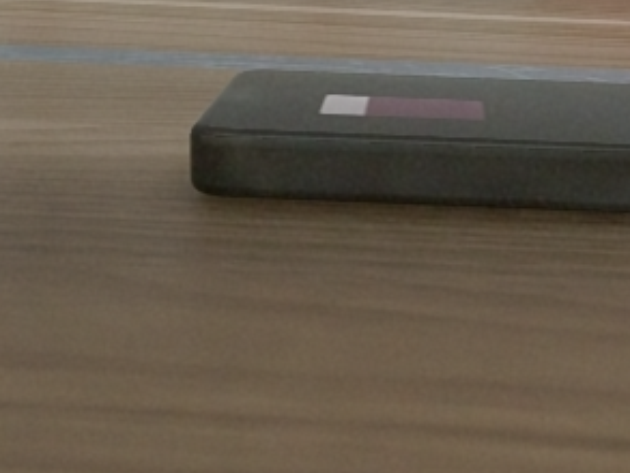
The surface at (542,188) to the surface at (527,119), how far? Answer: The segment joining the surface at (542,188) and the surface at (527,119) has a length of 1.9 cm.
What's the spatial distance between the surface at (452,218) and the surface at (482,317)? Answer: In the real scene, the surface at (452,218) and the surface at (482,317) are separated by 4.2 cm, point to point.
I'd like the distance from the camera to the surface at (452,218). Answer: From the viewpoint of this photo, the surface at (452,218) is 20.3 cm away.
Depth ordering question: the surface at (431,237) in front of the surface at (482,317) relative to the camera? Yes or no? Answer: No.
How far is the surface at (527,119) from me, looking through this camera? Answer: The distance between the lens and the surface at (527,119) is 21.8 cm.
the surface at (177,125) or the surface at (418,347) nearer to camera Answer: From the camera's viewpoint, the closer of the surface at (177,125) and the surface at (418,347) is the surface at (418,347).
